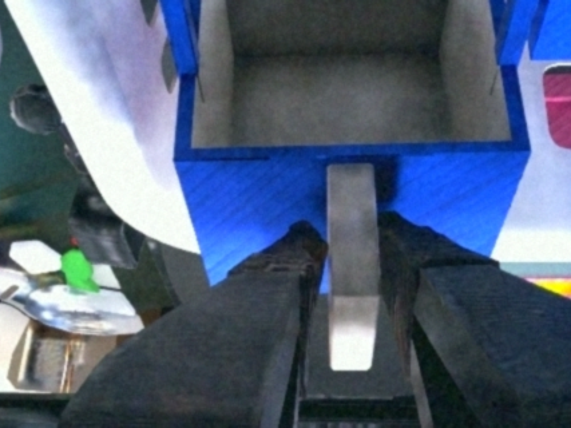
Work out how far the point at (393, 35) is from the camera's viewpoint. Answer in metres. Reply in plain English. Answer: About 0.213 meters from the camera.
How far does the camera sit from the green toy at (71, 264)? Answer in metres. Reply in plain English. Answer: Its depth is about 0.874 meters.
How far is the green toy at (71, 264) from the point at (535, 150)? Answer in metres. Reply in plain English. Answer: About 0.717 meters apart.
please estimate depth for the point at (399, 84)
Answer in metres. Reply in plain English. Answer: I'd estimate 0.213 meters.
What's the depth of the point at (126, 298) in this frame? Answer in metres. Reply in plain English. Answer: Depth: 0.983 meters.
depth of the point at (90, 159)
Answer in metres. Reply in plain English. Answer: Its depth is about 0.183 meters.
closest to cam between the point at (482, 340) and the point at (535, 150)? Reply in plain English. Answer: The point at (482, 340).
